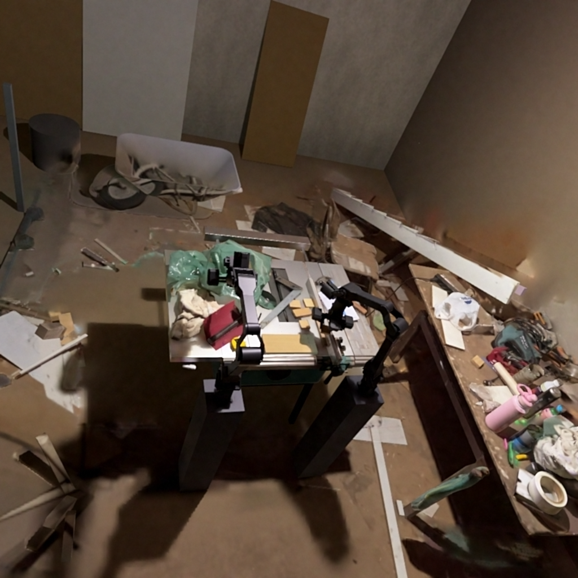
1. Check which of the flat metal strip near (287, 284) and the cream cloth near (190, 320) is farther from the camera.
the flat metal strip
2. depth of the masking tape roll near (547, 506)
Report lengths in meters. No need to be exact.
around 1.7 metres
3. Depth-wise, which is further back, the point at (346, 361) or the point at (303, 474)?
the point at (303, 474)
4. Next: the point at (537, 367) or the point at (206, 333), which is closer to the camera?
the point at (206, 333)
5. the point at (320, 266) further from lens than the point at (207, 291)
Return a boolean.
true
